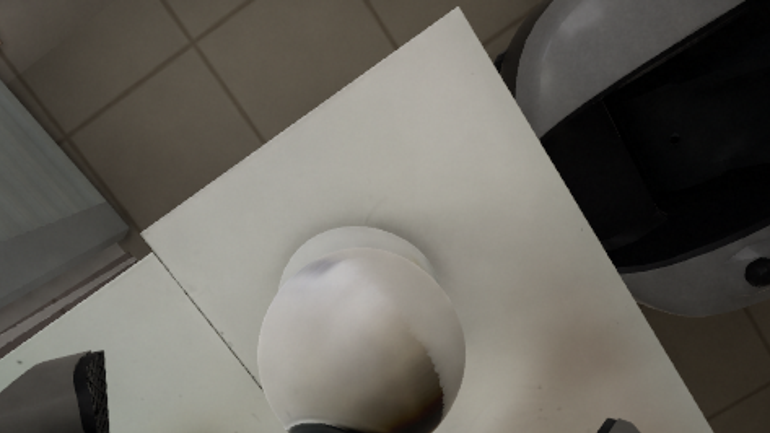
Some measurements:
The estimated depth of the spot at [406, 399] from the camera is 0.19 metres.
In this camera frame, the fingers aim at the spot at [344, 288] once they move up.
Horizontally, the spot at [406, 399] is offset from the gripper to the right.
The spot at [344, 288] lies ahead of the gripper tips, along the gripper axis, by 0.04 metres.
